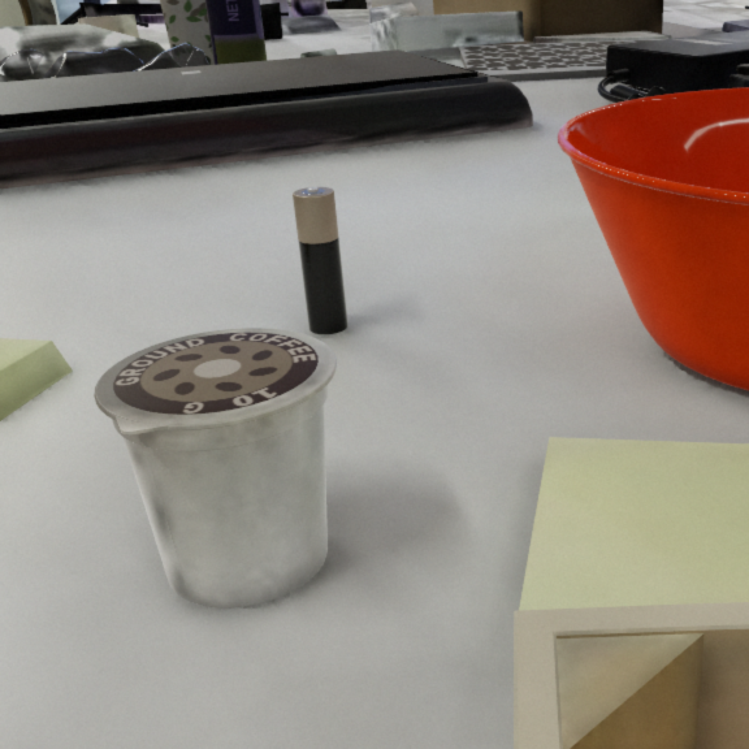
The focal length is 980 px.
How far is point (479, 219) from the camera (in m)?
0.474
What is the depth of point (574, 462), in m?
0.232
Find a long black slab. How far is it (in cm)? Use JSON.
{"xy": [251, 103], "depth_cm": 63.0}
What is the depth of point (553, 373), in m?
0.307
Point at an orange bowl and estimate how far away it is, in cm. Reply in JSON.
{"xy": [728, 230], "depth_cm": 24.5}
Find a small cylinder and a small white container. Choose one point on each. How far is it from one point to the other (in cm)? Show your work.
Small cylinder: pixel (314, 249), depth ≈ 32.9 cm
Small white container: pixel (193, 451), depth ≈ 18.5 cm
Gap across the image ≈ 5.7 cm
Depth gap = 32.9 - 18.5 = 14.4 cm
Straight-line distance = √(gap across the image² + depth gap²) = √(5.7² + 14.4²) = 15.5 cm
